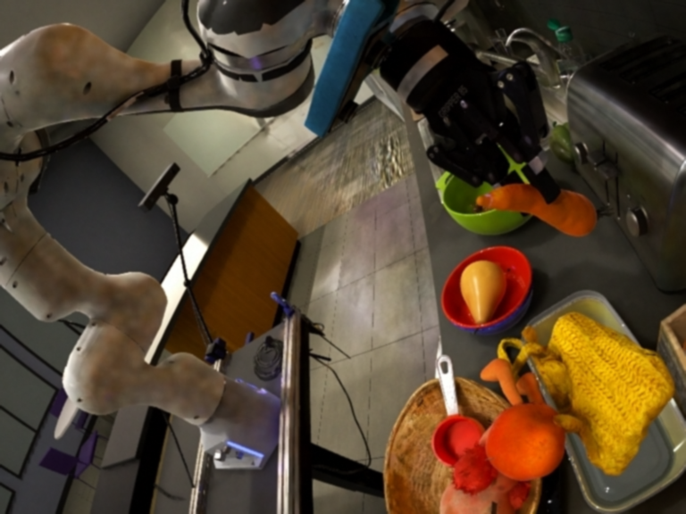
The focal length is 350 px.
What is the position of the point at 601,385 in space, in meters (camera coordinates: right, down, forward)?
(0.248, 0.124, 0.256)

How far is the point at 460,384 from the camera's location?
373 mm

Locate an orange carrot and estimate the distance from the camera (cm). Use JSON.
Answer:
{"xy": [522, 197], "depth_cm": 23.4}

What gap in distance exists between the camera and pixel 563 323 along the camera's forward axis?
332 millimetres

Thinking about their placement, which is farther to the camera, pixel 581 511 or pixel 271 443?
pixel 271 443

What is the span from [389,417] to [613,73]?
1484 mm

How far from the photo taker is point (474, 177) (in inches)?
11.16

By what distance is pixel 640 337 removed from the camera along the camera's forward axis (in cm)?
30.3

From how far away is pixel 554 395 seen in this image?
30.1cm

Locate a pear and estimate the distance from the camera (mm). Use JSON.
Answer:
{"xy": [481, 302], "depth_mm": 435}

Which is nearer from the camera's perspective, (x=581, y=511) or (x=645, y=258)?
(x=581, y=511)

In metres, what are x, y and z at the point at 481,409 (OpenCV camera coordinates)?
(0.162, 0.177, 0.360)

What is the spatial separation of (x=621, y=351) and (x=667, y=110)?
250 mm

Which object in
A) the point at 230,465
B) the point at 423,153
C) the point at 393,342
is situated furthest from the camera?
the point at 393,342

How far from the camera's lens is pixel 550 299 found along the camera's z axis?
1.410 feet

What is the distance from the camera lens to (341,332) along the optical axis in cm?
206.0

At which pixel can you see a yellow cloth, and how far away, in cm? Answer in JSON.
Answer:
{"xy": [582, 359], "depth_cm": 28.8}

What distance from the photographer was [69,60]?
0.719 ft

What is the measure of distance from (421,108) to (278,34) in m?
0.132

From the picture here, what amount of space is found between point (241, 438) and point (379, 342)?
1.326 m
